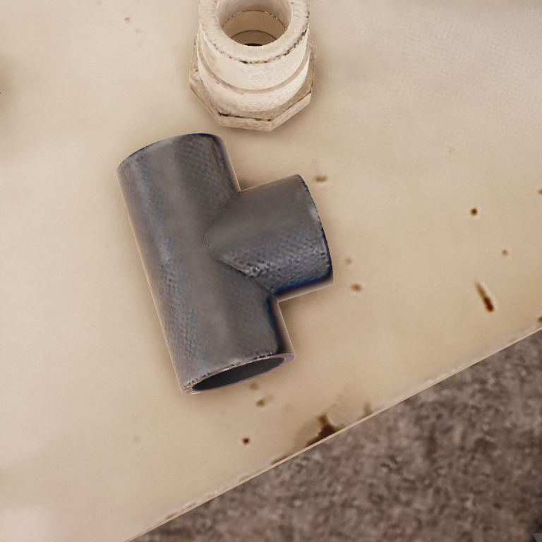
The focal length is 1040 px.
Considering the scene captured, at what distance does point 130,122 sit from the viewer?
0.328m

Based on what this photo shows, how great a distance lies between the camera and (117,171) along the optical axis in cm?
30.1

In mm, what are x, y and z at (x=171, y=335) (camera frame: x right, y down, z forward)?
(-27, 18, 286)

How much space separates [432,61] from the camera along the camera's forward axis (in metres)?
0.337

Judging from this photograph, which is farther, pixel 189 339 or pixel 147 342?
pixel 147 342

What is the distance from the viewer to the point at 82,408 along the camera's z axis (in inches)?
12.01

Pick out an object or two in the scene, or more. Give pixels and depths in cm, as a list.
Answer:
- cream pipe fitting [272, 81]: 30.6 cm
- dark grey tee fitting [173, 200]: 28.7 cm

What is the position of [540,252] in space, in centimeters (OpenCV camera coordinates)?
(8.3, -0.6, 32.1)

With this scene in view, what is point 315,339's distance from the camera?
312mm

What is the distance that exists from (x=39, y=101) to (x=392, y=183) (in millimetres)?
114

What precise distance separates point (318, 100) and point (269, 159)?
2.6 cm

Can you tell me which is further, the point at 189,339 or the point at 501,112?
the point at 501,112

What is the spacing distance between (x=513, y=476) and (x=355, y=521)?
16.2 cm

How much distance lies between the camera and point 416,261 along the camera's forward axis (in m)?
0.319

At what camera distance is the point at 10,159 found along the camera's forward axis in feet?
1.063

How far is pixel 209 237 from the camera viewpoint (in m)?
0.284

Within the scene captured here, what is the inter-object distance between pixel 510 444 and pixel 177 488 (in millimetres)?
787

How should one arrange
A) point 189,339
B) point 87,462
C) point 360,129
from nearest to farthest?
point 189,339 → point 87,462 → point 360,129
